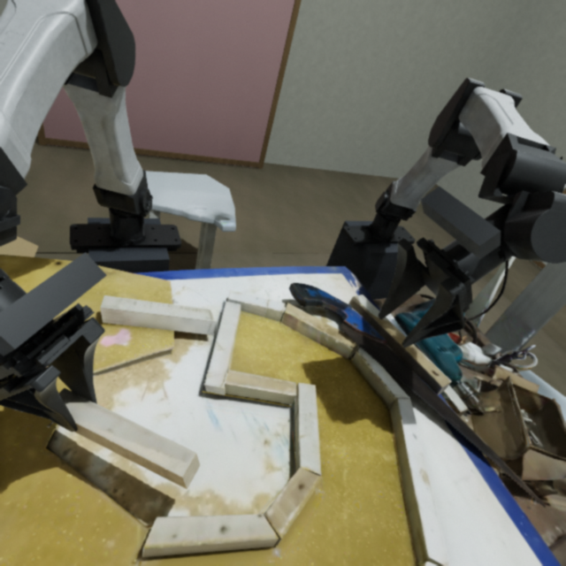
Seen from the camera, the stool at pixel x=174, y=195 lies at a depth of 135.4 cm.
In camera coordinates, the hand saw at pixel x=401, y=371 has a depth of 65.5 cm.
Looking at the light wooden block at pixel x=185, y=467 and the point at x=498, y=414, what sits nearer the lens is the light wooden block at pixel x=185, y=467.
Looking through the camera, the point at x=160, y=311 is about 57.9 cm away.
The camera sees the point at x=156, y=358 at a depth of 57.7 cm.
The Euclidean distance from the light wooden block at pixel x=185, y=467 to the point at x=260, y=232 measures 188.2 cm.
